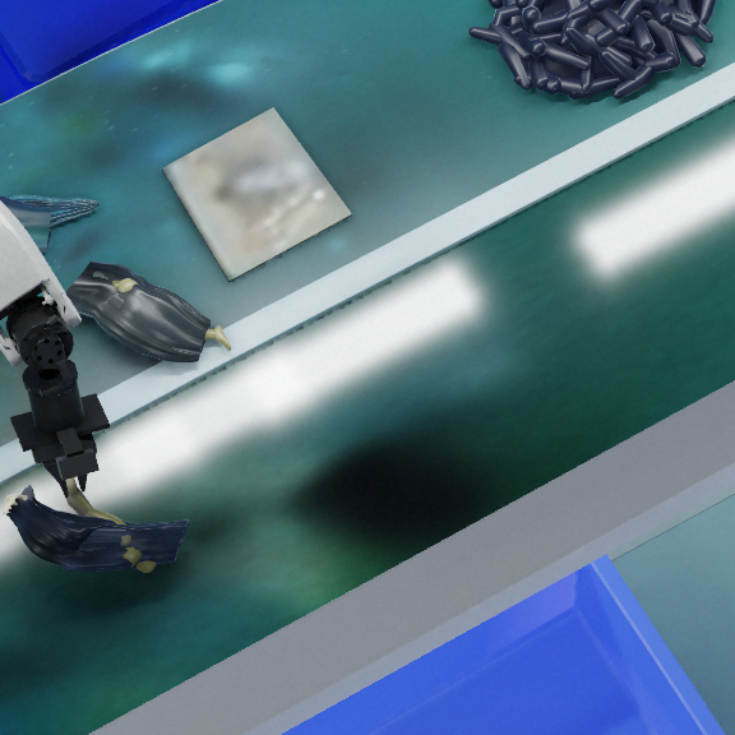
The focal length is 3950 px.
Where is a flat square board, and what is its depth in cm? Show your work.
Location: (236, 185)
Endpoints: (195, 225), (313, 160)
Size in pixels = √((313 - 195)² + (225 - 160)²) = 135 px
Physical size ≈ 16.8 cm
Depth = focal length · physical size / size in pixels = 3950 · 16.8 / 135 = 491.6 cm
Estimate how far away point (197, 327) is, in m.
4.638
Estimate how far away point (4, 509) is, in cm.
453.4
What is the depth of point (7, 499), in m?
4.538
